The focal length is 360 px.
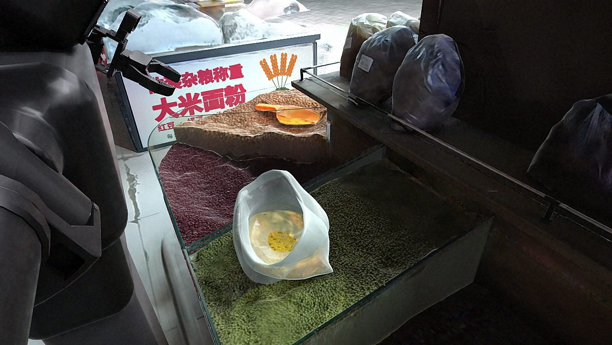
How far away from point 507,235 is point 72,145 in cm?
67.0

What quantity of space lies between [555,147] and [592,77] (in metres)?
0.13

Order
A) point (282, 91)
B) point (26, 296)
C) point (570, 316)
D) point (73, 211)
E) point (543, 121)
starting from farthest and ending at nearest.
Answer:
1. point (282, 91)
2. point (543, 121)
3. point (570, 316)
4. point (73, 211)
5. point (26, 296)

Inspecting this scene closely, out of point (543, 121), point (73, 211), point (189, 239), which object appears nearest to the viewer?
point (73, 211)

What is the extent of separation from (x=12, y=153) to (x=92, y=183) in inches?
4.80

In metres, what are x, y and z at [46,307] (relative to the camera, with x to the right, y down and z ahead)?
(-0.341, 0.177, 0.469)

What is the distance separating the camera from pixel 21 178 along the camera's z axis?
0.27 m

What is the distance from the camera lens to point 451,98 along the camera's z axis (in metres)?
0.69

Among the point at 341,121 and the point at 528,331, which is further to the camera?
the point at 341,121

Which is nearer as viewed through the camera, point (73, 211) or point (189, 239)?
point (73, 211)

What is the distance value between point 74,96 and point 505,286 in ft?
2.44

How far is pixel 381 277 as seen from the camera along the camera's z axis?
1.976 feet

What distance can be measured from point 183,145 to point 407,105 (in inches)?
35.00

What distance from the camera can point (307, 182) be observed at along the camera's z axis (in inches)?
32.33

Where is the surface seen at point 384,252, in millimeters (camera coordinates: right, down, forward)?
(142, 145, 647)

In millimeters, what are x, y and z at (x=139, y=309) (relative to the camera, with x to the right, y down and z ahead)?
(-281, 230, 602)

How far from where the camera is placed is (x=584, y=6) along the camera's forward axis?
0.54 meters

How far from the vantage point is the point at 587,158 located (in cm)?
50.2

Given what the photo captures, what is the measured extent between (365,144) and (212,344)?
3.254 ft

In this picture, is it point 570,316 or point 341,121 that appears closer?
point 570,316

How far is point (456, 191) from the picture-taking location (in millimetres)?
716

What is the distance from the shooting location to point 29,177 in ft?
0.89

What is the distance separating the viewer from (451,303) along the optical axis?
0.70 metres
